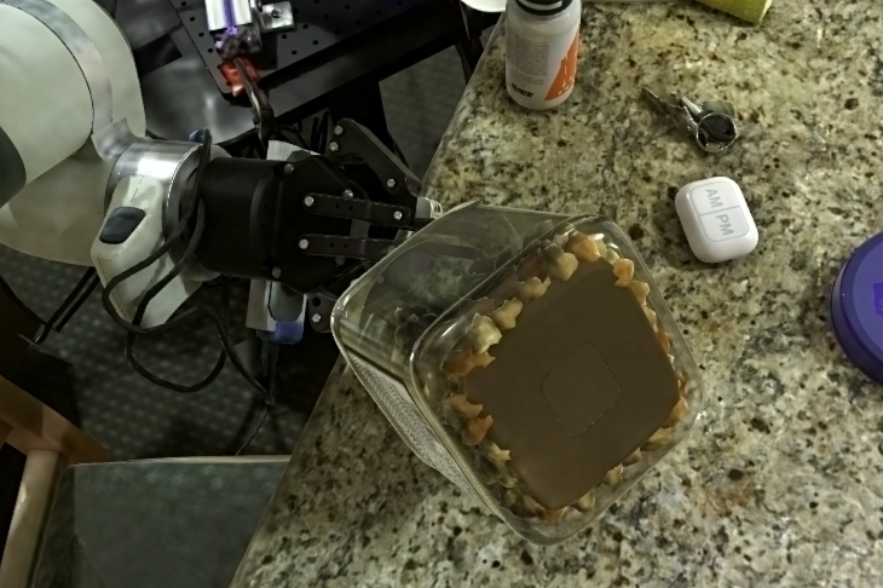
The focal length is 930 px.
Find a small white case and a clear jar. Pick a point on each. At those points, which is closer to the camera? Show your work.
Small white case: at (721, 236), depth ≈ 61.0 cm
Clear jar: at (544, 433), depth ≈ 40.2 cm
Comparison: 40.2 < 61.0
Answer: clear jar
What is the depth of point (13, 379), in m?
1.706
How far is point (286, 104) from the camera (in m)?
0.984
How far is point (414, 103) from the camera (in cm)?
188.0
